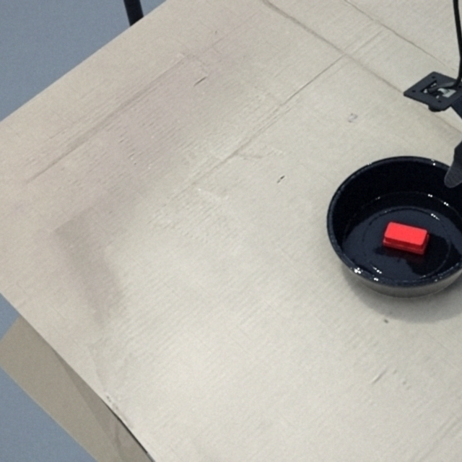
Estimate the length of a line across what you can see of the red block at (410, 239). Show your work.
Real size ~ 4.0 cm
Endpoints: (385, 233), (427, 243)
Size in pixels = sqrt((427 - 385)**2 + (243 - 233)**2) = 43 px
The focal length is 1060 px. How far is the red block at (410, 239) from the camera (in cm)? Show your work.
Distance = focal length * real size / size in pixels = 1060 * 4.0 / 43 = 98.6 cm
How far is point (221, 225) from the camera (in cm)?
103.4
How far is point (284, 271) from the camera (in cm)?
99.6
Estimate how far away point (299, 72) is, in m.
1.133
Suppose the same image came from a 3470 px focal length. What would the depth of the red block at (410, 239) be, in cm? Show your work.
Distance = focal length * real size / size in pixels = 3470 * 4.0 / 43 = 322.8 cm
